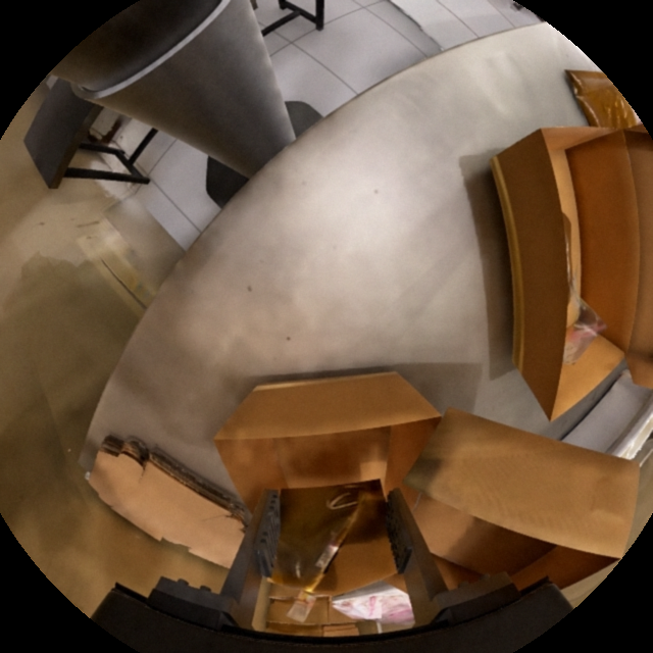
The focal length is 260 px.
Seen from the camera, the flattened brown cardboard boxes at column 128, row 491 lies at a depth of 0.179 m.
The depth of the sauce bag at column 334, row 530 exceeds that of point column 471, row 454 by 0.029 m.
Of the two, point column 253, row 454 and point column 371, row 436, the farther is point column 371, row 436.
